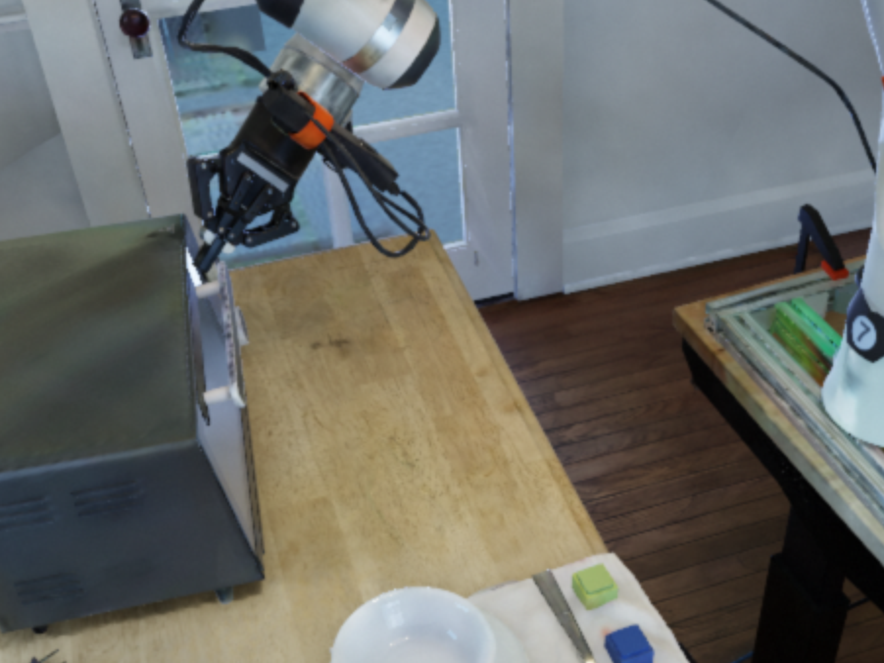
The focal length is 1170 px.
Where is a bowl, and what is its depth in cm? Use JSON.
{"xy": [412, 658], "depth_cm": 100.6}
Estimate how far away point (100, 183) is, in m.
2.392
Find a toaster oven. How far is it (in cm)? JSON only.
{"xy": [73, 332], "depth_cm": 105.3}
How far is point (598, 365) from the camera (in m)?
2.747
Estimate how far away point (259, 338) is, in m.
1.373
